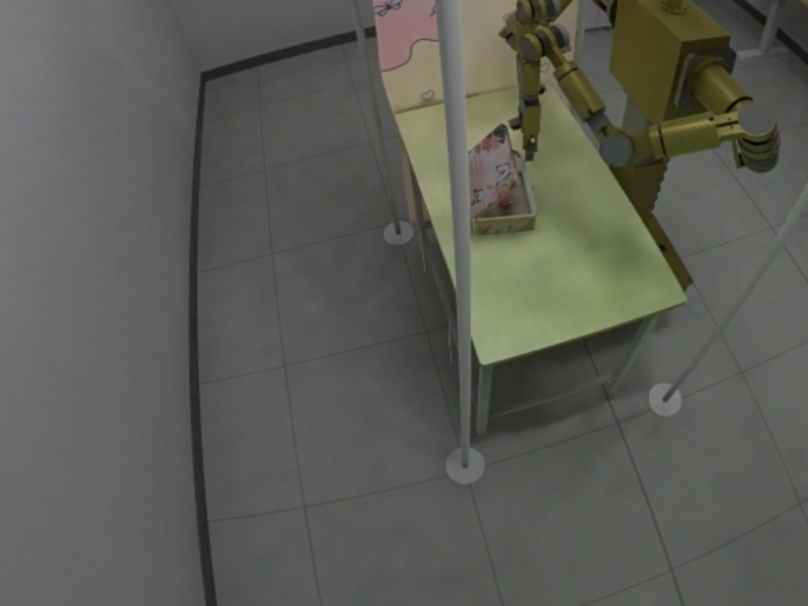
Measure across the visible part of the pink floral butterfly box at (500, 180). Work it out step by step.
Actual span: about 30.4 cm
Edges: (496, 127), (505, 233)
Apparent span = sqrt((505 - 496)^2 + (233 - 127)^2) = 106 px
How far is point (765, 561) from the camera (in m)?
1.377
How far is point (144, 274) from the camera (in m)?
1.963
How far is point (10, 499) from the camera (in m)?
0.890
